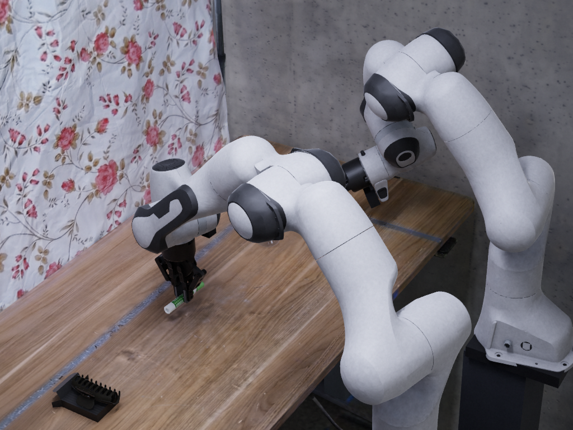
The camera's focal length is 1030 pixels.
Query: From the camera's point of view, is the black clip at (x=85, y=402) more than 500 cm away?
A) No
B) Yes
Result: A
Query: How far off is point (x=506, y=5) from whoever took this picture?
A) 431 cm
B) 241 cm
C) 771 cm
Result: B
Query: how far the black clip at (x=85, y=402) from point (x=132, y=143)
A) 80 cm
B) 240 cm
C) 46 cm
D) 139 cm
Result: A
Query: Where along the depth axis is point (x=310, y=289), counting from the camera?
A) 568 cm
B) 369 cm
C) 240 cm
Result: C
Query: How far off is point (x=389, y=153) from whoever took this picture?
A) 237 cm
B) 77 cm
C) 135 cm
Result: A
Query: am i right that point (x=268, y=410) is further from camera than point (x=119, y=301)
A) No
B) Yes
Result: A
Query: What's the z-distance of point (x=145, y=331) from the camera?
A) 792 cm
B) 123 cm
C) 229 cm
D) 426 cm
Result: C
